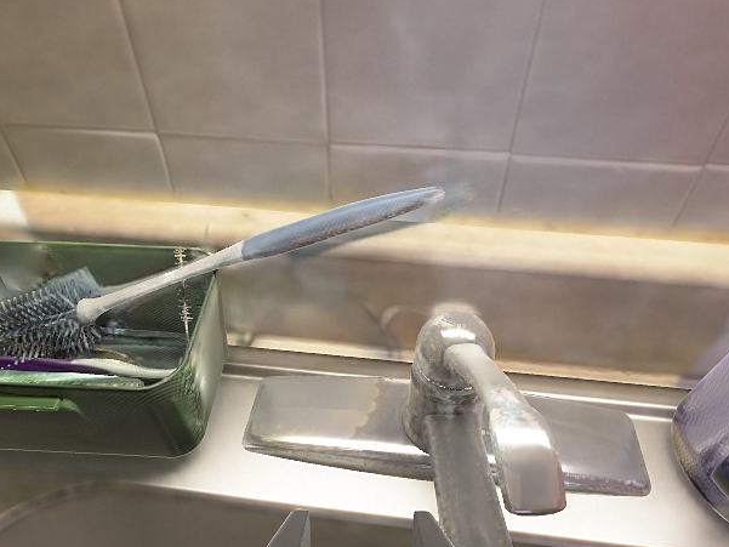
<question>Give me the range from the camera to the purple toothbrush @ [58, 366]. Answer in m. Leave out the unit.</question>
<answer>0.33</answer>
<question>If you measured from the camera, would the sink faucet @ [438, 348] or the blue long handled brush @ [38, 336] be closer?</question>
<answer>sink faucet</answer>
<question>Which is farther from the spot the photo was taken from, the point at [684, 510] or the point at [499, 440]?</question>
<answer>point at [684, 510]</answer>
